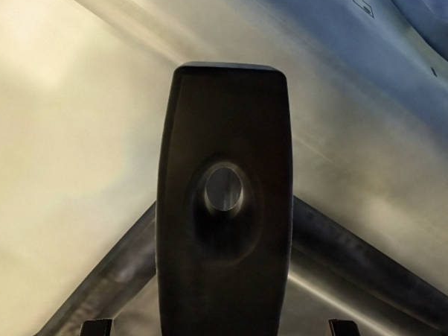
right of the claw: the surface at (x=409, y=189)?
yes
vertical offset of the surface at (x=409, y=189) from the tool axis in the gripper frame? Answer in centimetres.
up 1.2
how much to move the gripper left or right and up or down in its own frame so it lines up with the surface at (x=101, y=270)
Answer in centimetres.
left 3.9, down 2.4
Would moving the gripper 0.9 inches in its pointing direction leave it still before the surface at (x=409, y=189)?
yes
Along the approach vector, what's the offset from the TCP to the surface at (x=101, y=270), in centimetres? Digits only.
5.1
